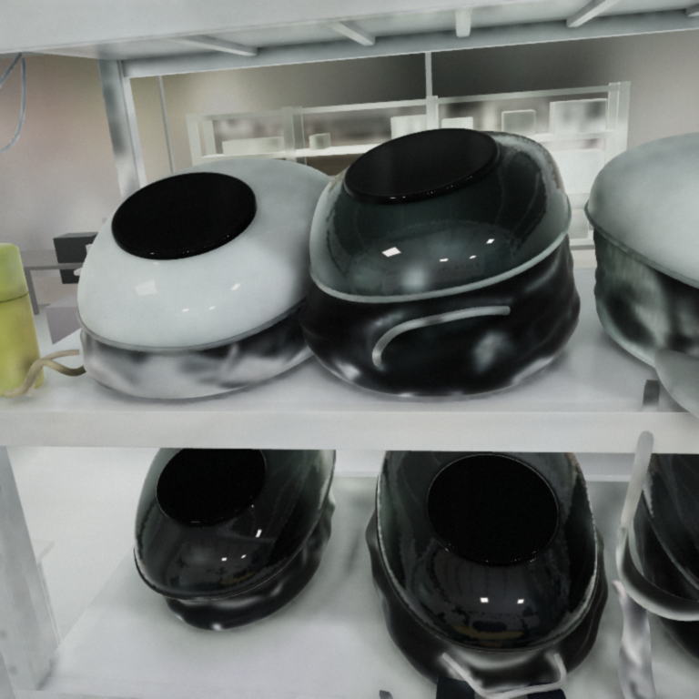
> hey which is further back, the surface at <474, 693> or the surface at <159, 458>
The surface at <159, 458>.
> What is the depth value of the surface at <604, 188>, in centimeters?
82.1 centimeters.
> In three-dimensional space, how far apart are the surface at <535, 431> and the surface at <592, 331>, in centimeters?
26.9 centimeters.
> I want to know how far the surface at <604, 188> is from the surface at <159, 458>. Report lengths in centimeters.
81.5 centimeters.
> Any idea how far the surface at <474, 693> is from the surface at <187, 605>, in centimeters?
43.4 centimeters.
> How far does the surface at <592, 331> lie from the point of view of this shot, in centimeters?
92.1 centimeters.
> Going by depth from the camera, is the surface at <535, 431> the nearer one relative to the surface at <187, 605>?
Yes.
